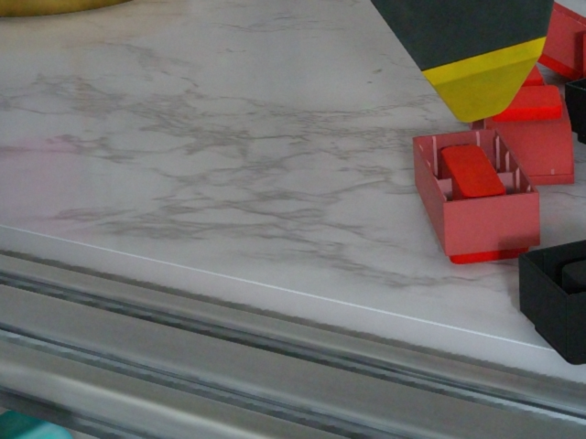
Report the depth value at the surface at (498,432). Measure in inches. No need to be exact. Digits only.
14
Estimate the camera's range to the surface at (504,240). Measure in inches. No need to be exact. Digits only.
17
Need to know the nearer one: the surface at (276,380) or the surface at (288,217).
surface at (276,380)
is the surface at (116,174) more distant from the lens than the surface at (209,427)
Yes
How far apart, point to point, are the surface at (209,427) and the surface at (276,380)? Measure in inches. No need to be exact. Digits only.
1
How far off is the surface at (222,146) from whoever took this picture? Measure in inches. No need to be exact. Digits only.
23
